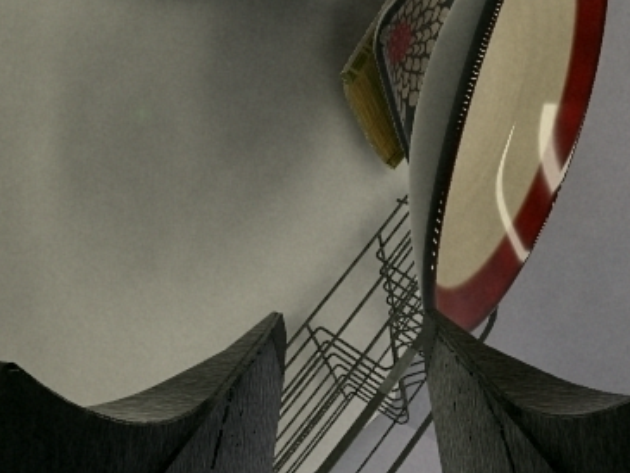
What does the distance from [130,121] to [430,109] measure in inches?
6.48

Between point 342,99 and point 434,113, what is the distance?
255 mm

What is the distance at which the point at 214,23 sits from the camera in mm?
271

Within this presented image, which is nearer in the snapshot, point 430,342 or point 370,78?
point 430,342

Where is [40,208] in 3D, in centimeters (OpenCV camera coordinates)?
(-12.9, -1.2, 23.8)

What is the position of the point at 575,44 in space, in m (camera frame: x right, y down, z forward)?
(0.141, -0.102, 0.262)

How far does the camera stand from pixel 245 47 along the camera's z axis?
297 millimetres

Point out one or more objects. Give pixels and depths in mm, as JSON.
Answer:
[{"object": "black wire dish rack", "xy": [403, 366], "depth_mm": 411}, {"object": "cream plate", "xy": [473, 104], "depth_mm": 221}]

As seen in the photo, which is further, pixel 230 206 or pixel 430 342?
pixel 230 206

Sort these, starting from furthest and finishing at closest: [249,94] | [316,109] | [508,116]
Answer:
[316,109] > [249,94] > [508,116]

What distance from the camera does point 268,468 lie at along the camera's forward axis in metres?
0.12

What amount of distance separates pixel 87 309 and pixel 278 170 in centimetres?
15.8

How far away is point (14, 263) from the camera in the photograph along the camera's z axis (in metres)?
0.24

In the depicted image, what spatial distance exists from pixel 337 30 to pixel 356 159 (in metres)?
0.12

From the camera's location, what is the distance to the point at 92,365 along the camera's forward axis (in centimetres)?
30.8

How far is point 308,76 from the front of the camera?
0.35 metres

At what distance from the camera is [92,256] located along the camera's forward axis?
0.905 feet

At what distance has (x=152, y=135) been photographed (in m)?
0.27
